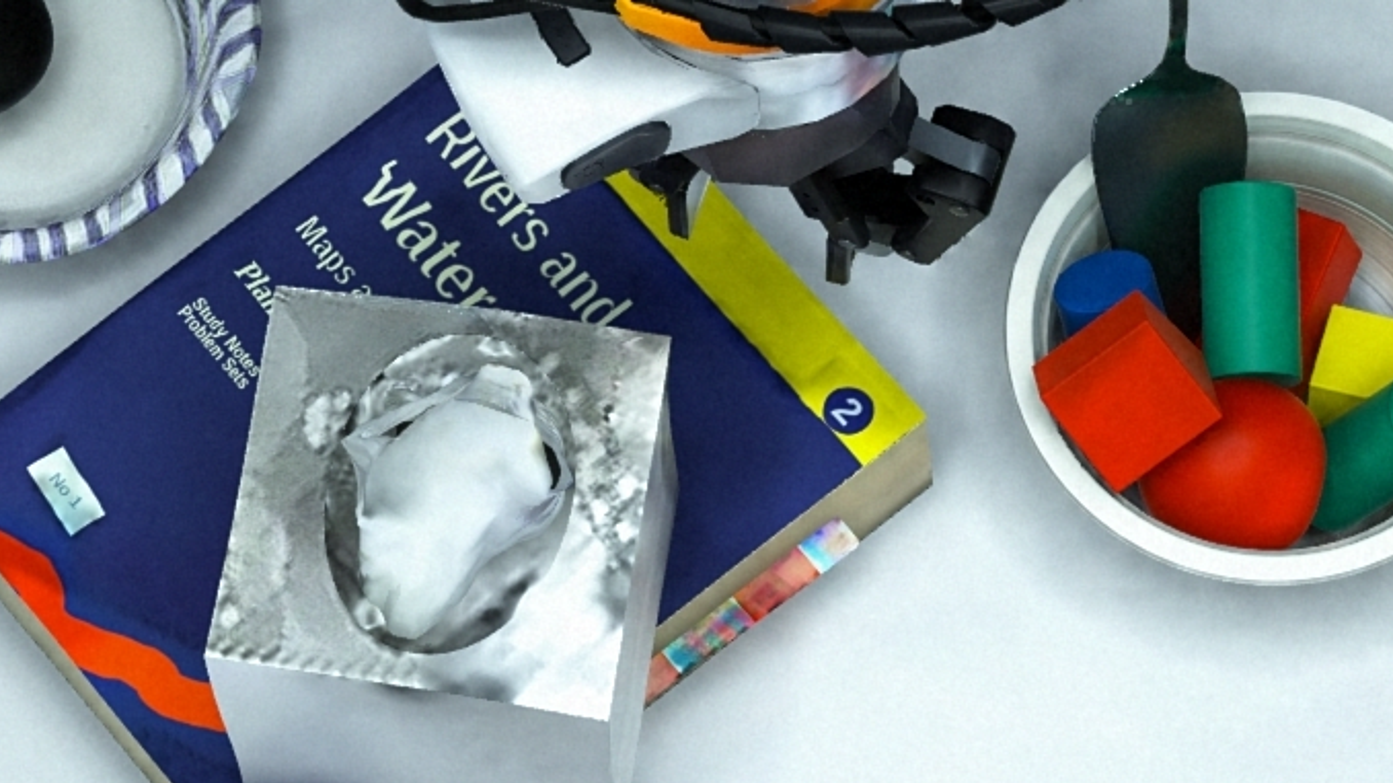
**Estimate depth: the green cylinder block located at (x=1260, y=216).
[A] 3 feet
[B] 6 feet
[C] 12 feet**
B

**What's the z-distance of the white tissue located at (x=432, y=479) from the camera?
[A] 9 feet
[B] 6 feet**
B

